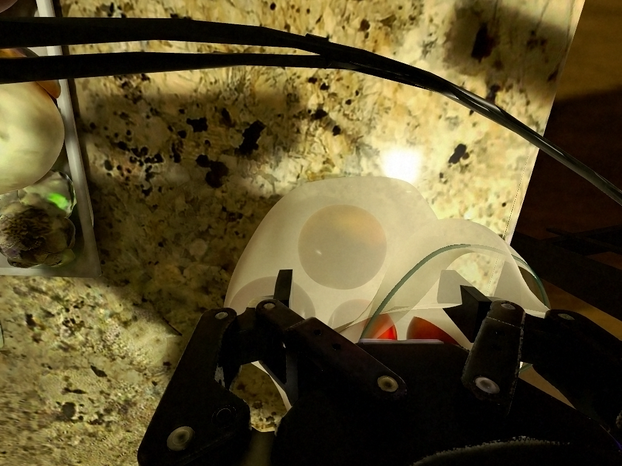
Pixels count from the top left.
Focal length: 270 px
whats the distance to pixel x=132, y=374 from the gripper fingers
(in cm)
around 27.4 cm
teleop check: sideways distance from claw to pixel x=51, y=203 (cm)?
22.1 cm to the left
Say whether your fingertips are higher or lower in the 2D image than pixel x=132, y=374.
higher
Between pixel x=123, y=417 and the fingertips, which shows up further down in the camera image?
pixel x=123, y=417
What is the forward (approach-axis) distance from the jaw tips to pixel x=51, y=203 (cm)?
around 3.8 cm
